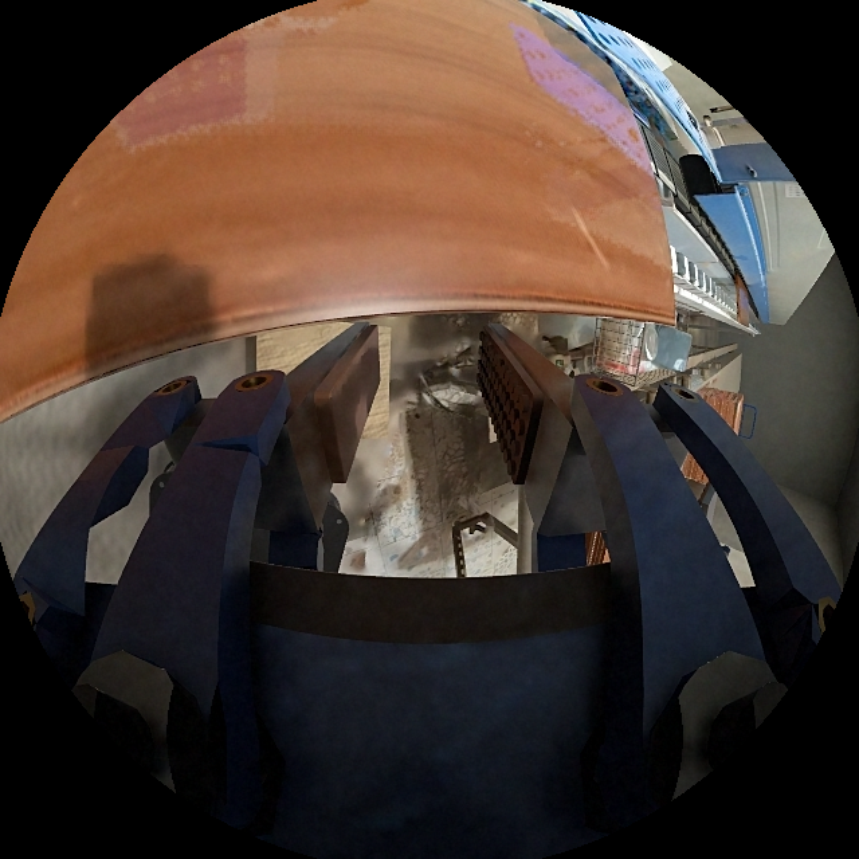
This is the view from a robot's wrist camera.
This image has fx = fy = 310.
offset from gripper axis to pixel (572, 239) (centimetres; positive means right and up) = [5.3, 4.3]
wrist-cam TCP alignment to pixel (505, 101) (centimetres; count right and up as positive) = [2.8, 10.0]
left-right and up-down from the gripper axis to pixel (631, 163) (centimetres; use signs: + is right and up) = [11.9, 11.0]
pixel (631, 163) depth (centimetres) = 10.1
forward distance from fingertips along the gripper's pointing direction to pixel (505, 101) (centimetres) = 2.0
